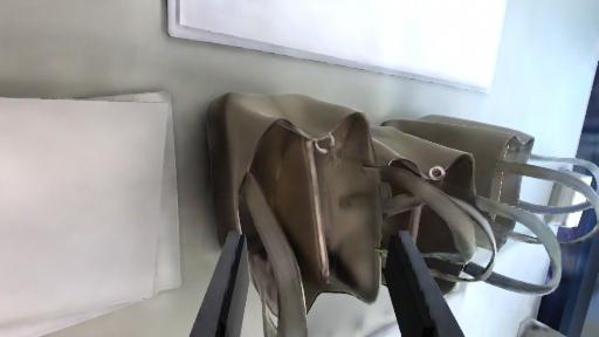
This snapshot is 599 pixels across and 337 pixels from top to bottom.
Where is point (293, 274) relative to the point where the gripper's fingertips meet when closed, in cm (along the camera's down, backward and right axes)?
(3.2, -7.6, -1.2)

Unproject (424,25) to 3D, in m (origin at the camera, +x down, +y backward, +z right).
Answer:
(-0.307, -0.717, 0.267)

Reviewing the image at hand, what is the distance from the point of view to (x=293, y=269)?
21.4cm

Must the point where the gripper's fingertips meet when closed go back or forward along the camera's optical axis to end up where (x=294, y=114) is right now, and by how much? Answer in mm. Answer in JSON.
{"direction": "forward", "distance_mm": 256}

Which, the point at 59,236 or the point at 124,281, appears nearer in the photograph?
the point at 59,236

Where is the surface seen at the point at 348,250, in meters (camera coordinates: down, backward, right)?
(0.115, -0.464, 0.067)

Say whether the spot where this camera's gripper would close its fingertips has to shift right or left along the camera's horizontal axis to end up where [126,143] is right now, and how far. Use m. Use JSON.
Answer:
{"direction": "left", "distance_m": 0.202}

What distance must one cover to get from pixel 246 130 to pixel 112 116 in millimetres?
152

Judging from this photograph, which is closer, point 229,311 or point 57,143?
point 229,311

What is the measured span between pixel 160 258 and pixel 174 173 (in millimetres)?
123

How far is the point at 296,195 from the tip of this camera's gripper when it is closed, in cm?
28.9

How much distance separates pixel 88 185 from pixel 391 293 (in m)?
0.35

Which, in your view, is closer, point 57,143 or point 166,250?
point 57,143

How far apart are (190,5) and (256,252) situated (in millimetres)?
373

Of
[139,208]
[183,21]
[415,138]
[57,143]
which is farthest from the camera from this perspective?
[415,138]

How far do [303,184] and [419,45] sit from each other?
1.639 ft

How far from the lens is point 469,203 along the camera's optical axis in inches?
14.77

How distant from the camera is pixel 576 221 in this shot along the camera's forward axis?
62.85 inches

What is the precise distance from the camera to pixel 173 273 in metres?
0.49

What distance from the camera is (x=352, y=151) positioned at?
0.40 metres

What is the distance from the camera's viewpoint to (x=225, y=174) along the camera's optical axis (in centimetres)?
44.6

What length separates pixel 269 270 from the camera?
0.48 metres

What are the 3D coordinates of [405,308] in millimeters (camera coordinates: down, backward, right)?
(47, -113, 36)

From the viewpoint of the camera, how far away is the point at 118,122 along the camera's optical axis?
368 millimetres

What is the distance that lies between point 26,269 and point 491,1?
1072 mm

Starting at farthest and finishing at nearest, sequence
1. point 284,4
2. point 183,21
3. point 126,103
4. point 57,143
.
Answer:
point 284,4 → point 183,21 → point 126,103 → point 57,143

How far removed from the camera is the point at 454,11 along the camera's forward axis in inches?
30.37
